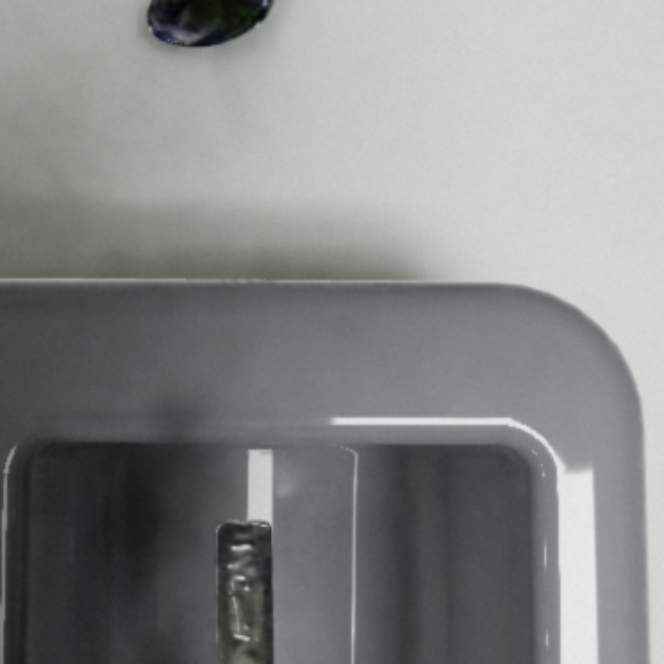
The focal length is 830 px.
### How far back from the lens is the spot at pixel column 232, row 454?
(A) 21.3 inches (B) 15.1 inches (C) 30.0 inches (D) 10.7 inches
(D)

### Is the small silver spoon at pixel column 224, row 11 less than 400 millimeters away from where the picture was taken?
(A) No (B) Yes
(B)

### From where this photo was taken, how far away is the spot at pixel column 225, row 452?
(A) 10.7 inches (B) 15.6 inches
(A)

